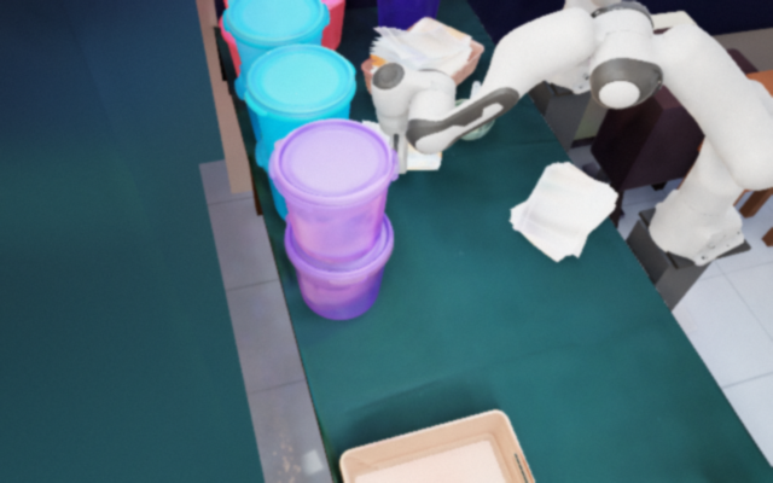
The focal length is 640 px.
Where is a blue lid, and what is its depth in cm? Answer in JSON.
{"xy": [308, 67], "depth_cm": 127.5}
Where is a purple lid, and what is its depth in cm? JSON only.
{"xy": [346, 147], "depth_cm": 114.2}
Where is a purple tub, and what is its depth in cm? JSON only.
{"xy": [346, 226], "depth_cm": 111.7}
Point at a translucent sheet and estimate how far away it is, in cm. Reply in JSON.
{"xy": [441, 39], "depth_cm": 176.5}
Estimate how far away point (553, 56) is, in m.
1.156
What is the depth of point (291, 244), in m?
1.220
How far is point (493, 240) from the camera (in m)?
1.502
